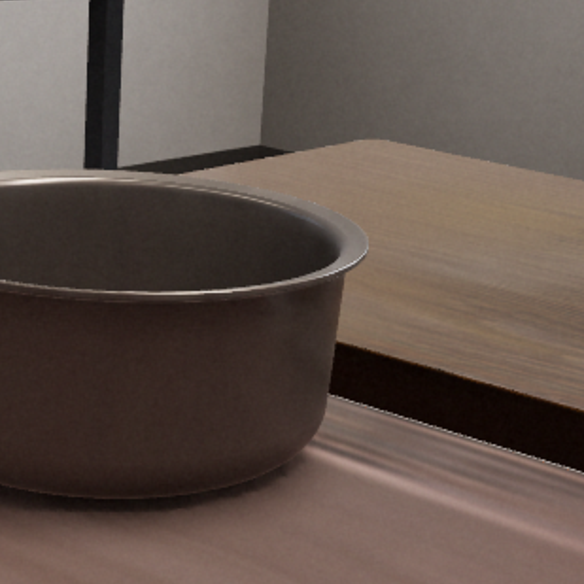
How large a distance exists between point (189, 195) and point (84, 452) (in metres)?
0.119

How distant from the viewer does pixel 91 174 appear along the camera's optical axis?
0.490 meters

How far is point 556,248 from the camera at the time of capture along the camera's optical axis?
34.41 inches

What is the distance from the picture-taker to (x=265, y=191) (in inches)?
18.97

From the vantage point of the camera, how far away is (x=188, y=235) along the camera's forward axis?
490 mm

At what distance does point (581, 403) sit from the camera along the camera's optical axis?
0.638m

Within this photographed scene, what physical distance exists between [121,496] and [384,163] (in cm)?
68.0

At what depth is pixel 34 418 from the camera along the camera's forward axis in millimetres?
387

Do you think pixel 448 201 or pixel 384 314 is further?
pixel 448 201

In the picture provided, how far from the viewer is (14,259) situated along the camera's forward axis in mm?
483

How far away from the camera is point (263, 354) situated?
0.397 metres

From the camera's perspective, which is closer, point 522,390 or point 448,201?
point 522,390

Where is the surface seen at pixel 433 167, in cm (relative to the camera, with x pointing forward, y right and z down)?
(105.8, 8.7, -7.7)

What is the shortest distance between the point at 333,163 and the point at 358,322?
0.339 metres

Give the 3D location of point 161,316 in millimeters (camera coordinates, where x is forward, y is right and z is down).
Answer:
(380, -29, 5)

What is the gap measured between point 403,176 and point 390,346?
13.65 inches
